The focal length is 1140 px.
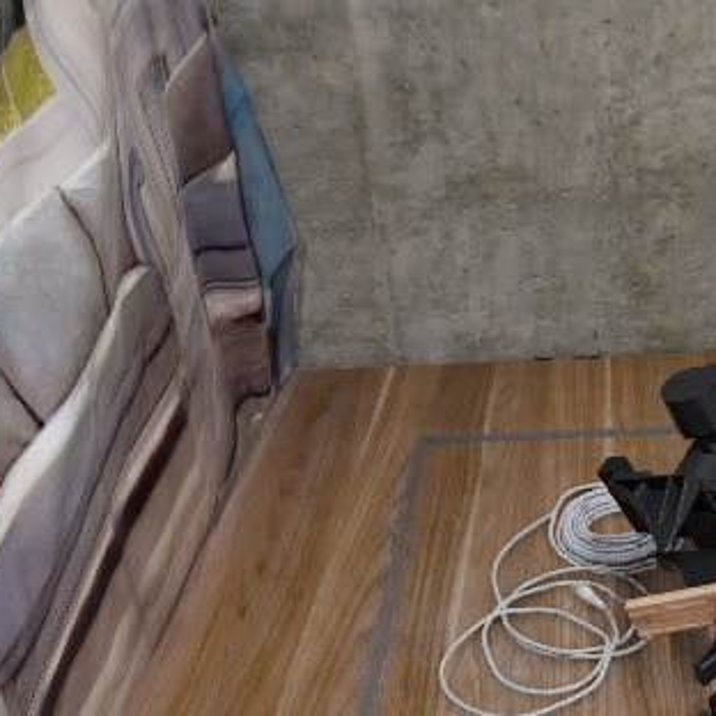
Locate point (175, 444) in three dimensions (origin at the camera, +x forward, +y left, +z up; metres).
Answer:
(1.406, 0.218, -0.105)

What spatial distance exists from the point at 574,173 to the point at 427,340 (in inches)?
14.27

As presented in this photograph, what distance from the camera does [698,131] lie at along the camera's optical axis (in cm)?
158.2

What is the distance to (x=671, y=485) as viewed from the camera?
107.7 cm

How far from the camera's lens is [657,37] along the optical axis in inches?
60.47

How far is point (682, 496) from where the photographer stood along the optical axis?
105.0cm

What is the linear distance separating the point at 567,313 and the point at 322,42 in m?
0.54

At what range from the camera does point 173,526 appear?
4.583 feet

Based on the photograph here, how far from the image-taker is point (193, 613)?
4.505 feet

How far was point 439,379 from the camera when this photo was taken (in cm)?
178.8

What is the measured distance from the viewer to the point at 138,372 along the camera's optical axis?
132.3cm

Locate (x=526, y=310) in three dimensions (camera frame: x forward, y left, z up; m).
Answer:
(1.766, -0.265, 0.073)
